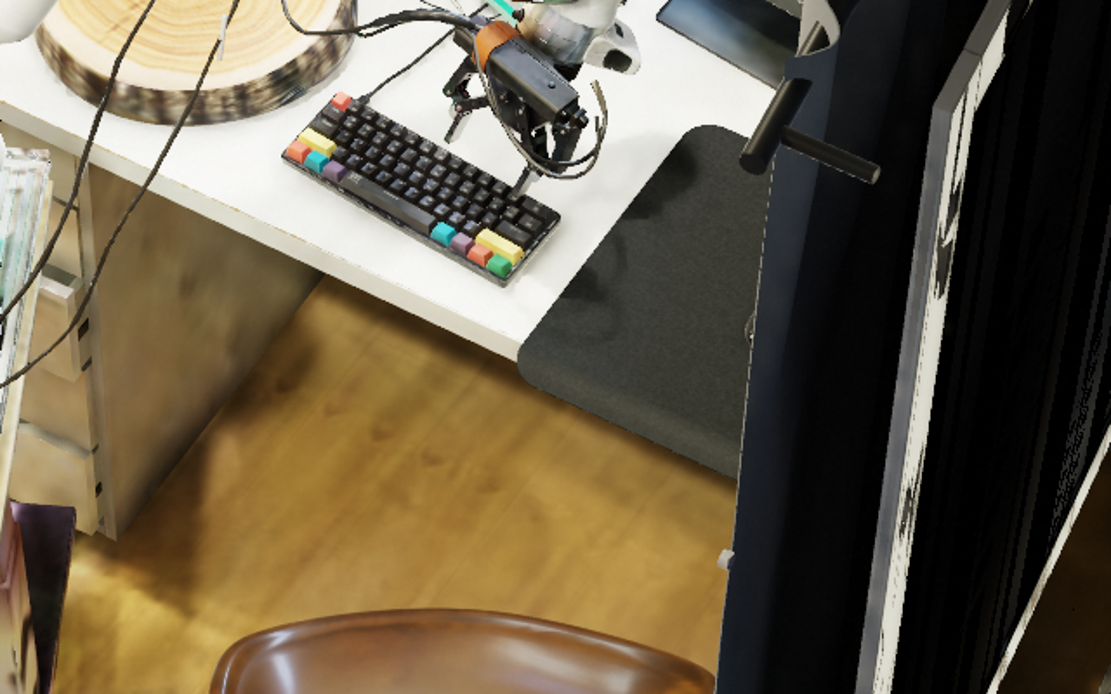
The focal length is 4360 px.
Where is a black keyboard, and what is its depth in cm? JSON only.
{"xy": [379, 153], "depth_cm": 458.7}
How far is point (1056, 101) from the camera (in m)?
3.148
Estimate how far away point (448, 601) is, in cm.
517.0
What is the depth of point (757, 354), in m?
2.818
